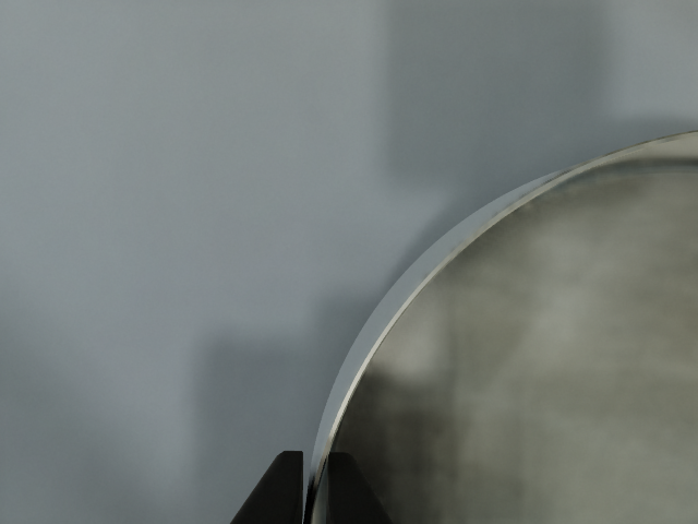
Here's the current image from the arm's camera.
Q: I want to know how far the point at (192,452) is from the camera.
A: 177mm
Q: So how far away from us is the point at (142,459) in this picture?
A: 177mm
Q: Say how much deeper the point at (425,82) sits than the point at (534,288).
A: 49mm
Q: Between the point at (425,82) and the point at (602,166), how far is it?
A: 60mm
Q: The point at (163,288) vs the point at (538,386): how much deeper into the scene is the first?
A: 48mm
